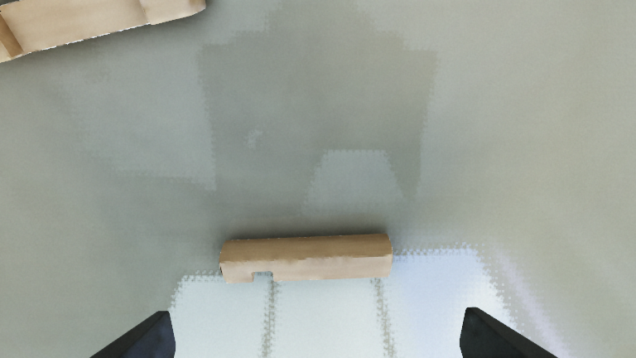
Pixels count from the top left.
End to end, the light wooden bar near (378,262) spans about six centimetres.
